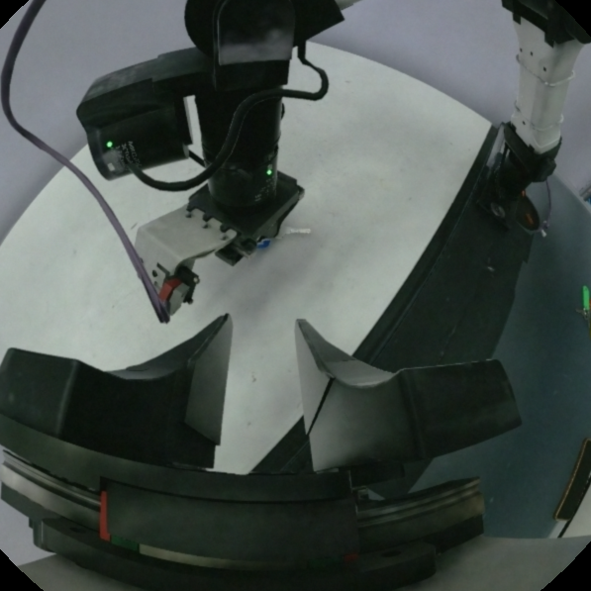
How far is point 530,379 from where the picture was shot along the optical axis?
10.43 inches

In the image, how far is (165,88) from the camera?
0.314 ft

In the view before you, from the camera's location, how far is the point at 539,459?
226 mm

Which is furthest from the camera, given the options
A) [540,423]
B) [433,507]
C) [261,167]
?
[540,423]

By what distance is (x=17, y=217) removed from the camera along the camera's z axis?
377mm

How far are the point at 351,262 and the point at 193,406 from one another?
0.898 feet

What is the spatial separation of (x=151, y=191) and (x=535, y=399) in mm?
657

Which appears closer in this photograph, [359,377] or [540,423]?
[359,377]

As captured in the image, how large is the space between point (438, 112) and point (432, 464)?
2.081 ft

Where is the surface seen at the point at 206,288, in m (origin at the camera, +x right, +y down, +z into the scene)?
(-0.107, -0.008, 0.312)

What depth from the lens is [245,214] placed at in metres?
0.20

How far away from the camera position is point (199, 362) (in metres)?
0.08

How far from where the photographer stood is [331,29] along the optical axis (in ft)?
1.70

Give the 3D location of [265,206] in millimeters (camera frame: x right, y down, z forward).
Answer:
(-24, -72, 209)

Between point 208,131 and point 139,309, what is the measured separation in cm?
25.1

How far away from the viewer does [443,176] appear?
0.37 m

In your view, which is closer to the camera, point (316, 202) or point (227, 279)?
point (227, 279)

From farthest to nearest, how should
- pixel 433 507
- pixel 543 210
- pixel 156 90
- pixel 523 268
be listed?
pixel 543 210 → pixel 523 268 → pixel 156 90 → pixel 433 507

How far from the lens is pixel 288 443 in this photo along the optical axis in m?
0.27

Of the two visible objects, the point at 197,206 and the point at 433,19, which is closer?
the point at 197,206

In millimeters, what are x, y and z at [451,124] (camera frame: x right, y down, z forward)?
(329, -355, 416)

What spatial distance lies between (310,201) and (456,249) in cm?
21.5

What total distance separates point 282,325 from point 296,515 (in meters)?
0.28
